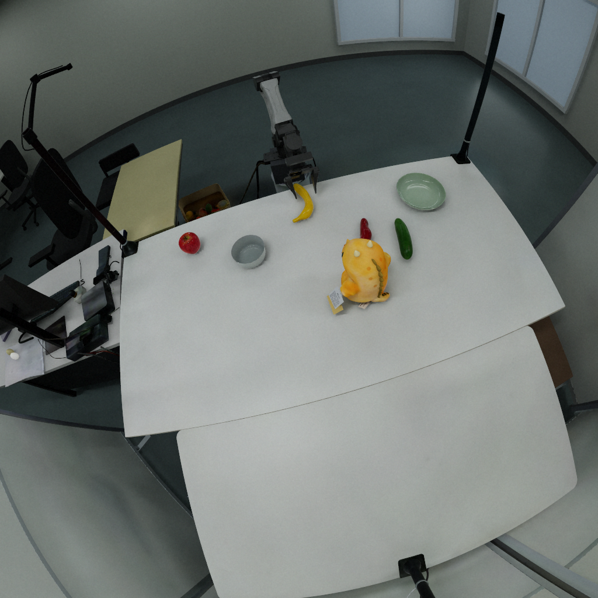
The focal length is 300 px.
Query: which of the chair at [115, 160] and the monitor at [12, 301] does the camera see from farther away
Result: chair
Query: Need depth of the yellow banana at [302, 193] from the camera. Answer in centimeters. Number only.
Result: 109.2
Query: Who's farther from the camera here, the gray bowl at [251, 249] or the orange toy dinosaur at [369, 260]?
Result: gray bowl
Query: In terms of depth, which comes first from the camera: pixel [14, 334] or pixel [100, 406]?
Result: pixel [14, 334]
Query: Depth ordering question: pixel [143, 329] in front of pixel [360, 265] relative to the camera? Answer yes or no.
Result: no
Query: What depth does the camera see pixel [353, 453] at in centimeters? Number only.
Result: 73.7
Query: How far into the scene is pixel [596, 210], counting from the camera in centimeters? Number only.
Result: 84.8
Query: Estimate depth: pixel [405, 155]. Answer in centimeters. Number only.
Result: 220.8
